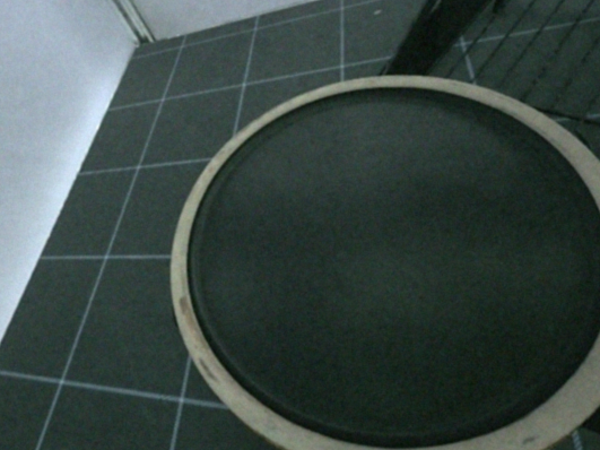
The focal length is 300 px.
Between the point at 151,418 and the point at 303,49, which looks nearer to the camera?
the point at 151,418

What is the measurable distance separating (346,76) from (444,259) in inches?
11.29

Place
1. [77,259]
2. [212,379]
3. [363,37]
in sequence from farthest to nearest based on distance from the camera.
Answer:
[363,37], [77,259], [212,379]

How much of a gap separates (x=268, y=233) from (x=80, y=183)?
0.340m

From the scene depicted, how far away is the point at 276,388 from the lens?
0.204ft

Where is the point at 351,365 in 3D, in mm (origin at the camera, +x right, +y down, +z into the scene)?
(10, 29, 62)

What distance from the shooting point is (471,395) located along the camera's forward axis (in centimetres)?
5.7

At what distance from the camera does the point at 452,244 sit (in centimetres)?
7.1

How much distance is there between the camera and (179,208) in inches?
10.68

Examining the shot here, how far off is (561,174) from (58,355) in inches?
12.55

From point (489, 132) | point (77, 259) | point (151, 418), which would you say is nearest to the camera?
point (489, 132)

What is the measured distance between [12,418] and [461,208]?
0.327 meters

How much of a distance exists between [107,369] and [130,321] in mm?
37

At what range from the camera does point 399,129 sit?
89 millimetres

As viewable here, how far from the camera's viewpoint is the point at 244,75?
1.136ft

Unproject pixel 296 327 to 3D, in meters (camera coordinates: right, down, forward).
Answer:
(-0.001, 0.023, 0.068)

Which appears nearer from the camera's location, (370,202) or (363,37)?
(370,202)

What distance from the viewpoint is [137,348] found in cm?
21.4

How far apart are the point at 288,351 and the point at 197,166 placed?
10.37 inches

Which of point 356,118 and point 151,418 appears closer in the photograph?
point 356,118

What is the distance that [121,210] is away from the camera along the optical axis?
11.20 inches

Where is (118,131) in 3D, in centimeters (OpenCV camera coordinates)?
(-22.3, -11.4, 34.7)

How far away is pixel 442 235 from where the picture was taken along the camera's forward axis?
72 mm
